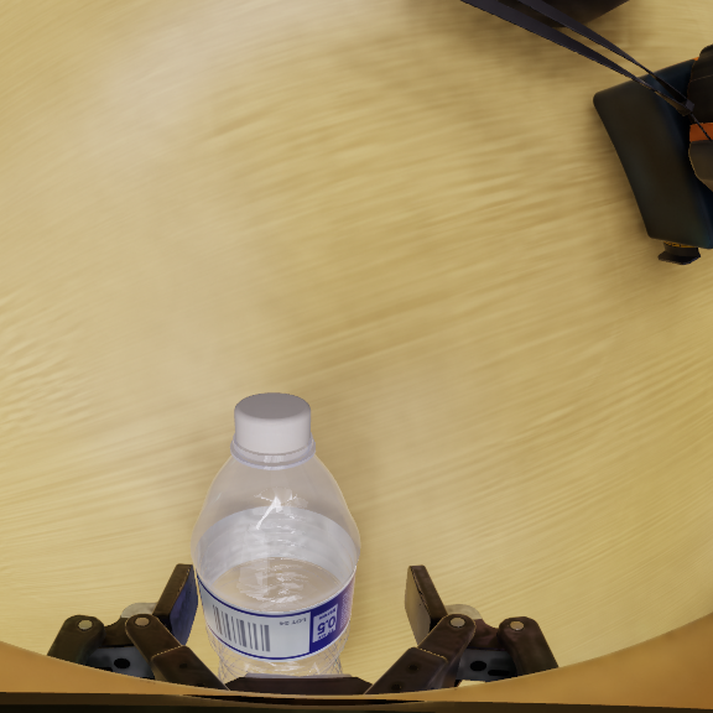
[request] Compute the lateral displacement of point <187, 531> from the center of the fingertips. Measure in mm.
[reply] left 56 mm
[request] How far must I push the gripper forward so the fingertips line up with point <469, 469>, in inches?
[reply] 0.9 in
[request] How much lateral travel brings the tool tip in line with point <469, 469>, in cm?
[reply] right 7.8 cm
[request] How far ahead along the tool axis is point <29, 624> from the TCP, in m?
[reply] 0.042 m
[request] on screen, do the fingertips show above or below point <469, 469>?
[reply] below
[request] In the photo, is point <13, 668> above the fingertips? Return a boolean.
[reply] false
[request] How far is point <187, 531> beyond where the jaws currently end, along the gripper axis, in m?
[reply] 0.026 m
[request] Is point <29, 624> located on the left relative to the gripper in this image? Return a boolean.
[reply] true
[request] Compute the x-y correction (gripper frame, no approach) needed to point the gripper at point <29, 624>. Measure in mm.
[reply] left 189 mm and down 99 mm
